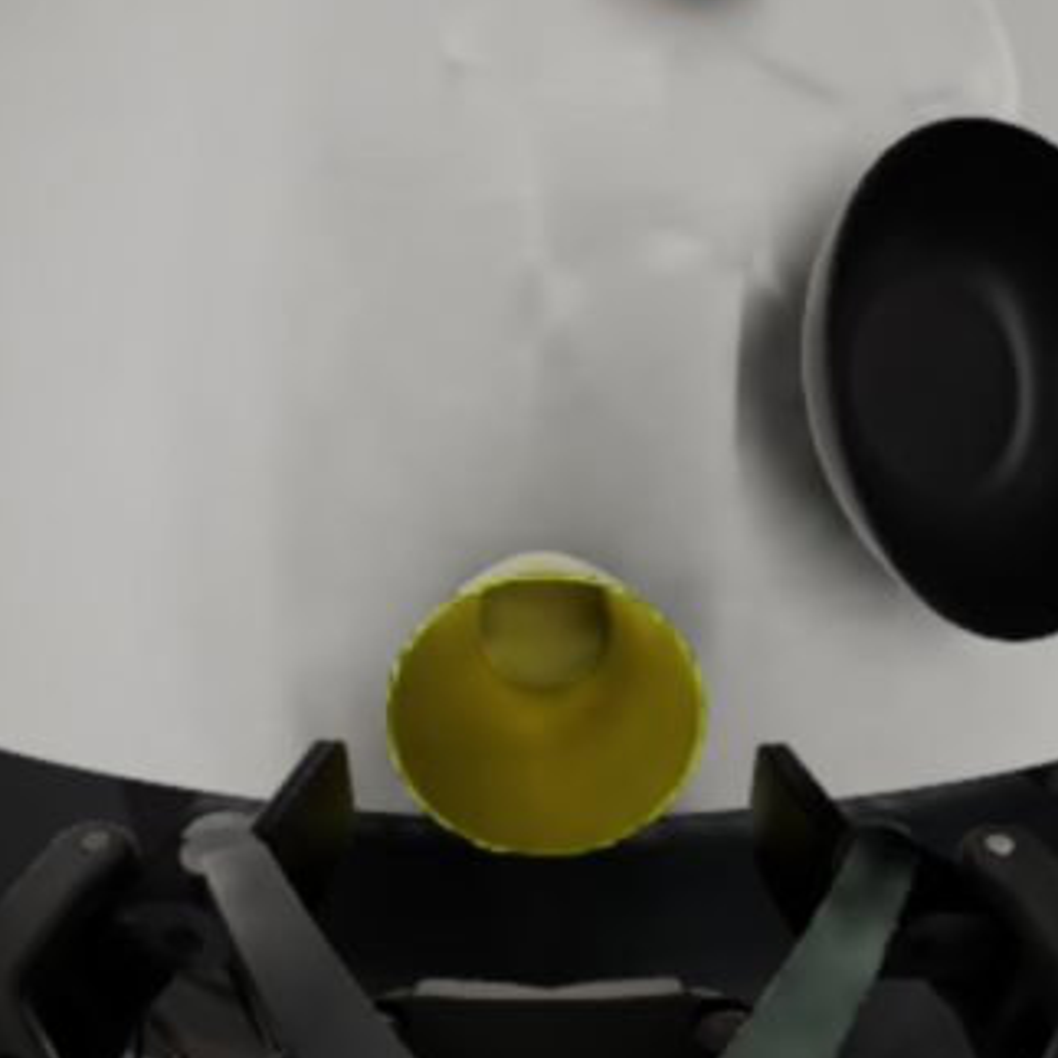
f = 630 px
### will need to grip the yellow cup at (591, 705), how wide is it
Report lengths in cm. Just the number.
7.8

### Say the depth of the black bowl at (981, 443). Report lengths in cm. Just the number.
21.3

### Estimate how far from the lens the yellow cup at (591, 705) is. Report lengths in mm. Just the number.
208

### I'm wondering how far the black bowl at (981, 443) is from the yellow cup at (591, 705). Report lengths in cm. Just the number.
19.1

